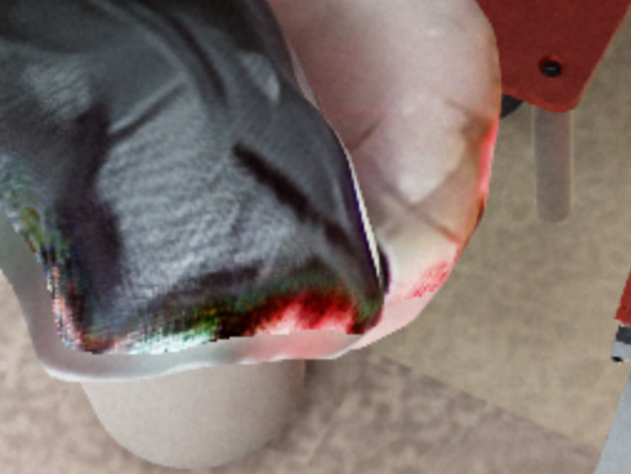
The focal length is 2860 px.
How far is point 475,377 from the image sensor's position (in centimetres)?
156.8

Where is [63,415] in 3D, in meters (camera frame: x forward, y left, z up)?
(1.577, 0.138, -0.098)

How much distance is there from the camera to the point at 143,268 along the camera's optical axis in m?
1.171

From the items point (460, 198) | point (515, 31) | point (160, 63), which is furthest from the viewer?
point (515, 31)

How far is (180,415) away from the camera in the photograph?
1476 mm

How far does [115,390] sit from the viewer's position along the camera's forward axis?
57.60 inches

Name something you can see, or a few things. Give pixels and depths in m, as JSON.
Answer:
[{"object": "black bag", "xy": [308, 188], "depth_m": 1.163}]

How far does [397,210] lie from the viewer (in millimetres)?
1229

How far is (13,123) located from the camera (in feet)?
3.863

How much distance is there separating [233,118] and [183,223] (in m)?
0.048

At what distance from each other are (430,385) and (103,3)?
451 millimetres

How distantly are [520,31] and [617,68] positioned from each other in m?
0.297

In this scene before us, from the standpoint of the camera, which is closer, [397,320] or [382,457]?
[397,320]

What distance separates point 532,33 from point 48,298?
1.024ft

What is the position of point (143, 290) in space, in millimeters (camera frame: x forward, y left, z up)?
(1173, 70, -22)

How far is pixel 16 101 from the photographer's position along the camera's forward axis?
1180mm

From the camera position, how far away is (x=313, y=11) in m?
1.280
